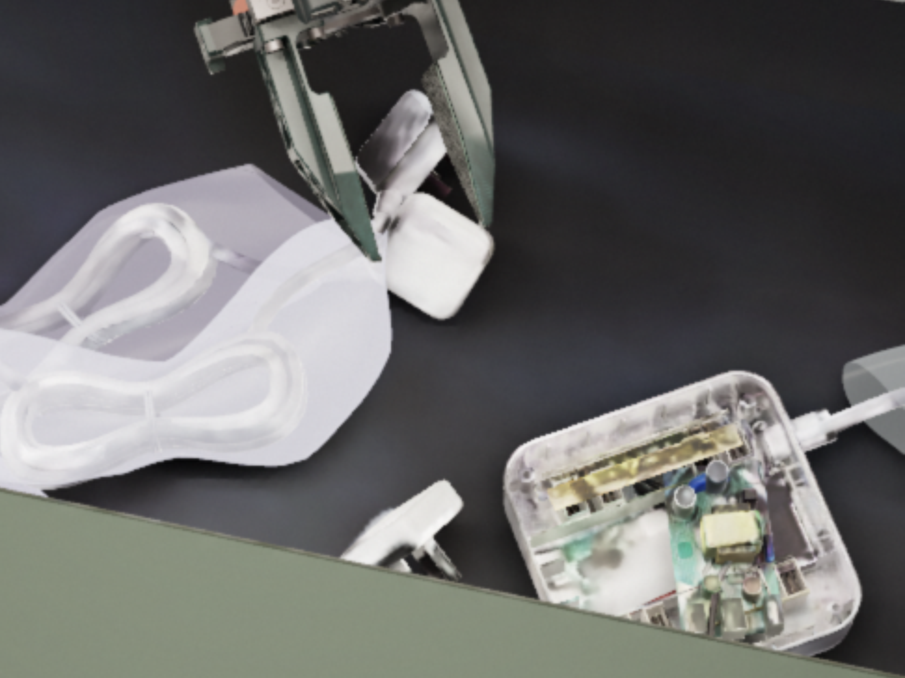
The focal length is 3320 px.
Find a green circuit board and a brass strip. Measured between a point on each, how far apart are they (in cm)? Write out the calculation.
Green circuit board: at (734, 505), depth ≈ 113.0 cm
Brass strip: at (593, 481), depth ≈ 114.2 cm
Gap in the image plane ≈ 4.8 cm
Depth gap = 114.2 − 113.0 = 1.2 cm
Total distance = √(gap in the image plane² + depth gap²) = √(4.8² + 1.2²) = 4.9 cm
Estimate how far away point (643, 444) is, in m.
1.17
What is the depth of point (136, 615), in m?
0.52
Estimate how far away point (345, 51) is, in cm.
123.6
